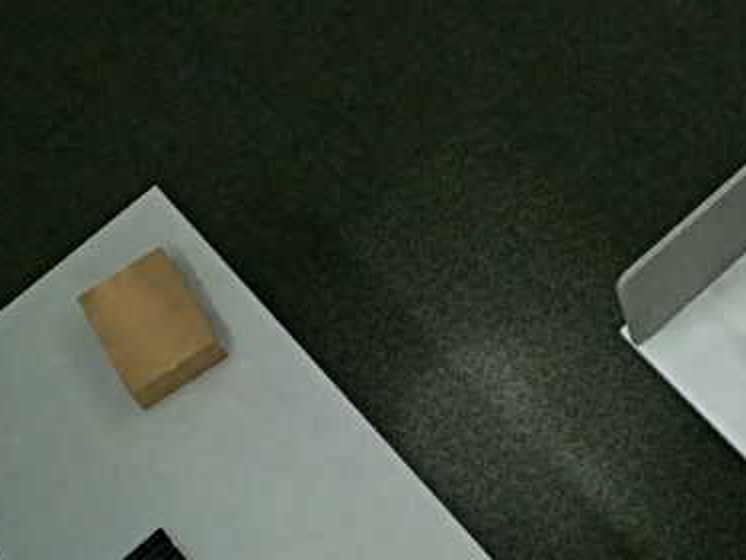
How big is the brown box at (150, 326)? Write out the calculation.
Physical size ~ 27.4 cm
Edges: (117, 272), (184, 383)
Size in the image = sqrt((184 - 117)**2 + (383 - 272)**2) = 130 px
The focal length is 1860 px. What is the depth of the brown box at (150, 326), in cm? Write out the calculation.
Depth = focal length * physical size / size in the image = 1860 * 27.4 / 130 = 392.0 cm
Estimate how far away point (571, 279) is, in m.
4.55
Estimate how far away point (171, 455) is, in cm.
371.2
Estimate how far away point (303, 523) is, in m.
3.59
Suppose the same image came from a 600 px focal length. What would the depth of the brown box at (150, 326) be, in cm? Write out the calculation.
Depth = focal length * physical size / size in the image = 600 * 27.4 / 130 = 126.5 cm
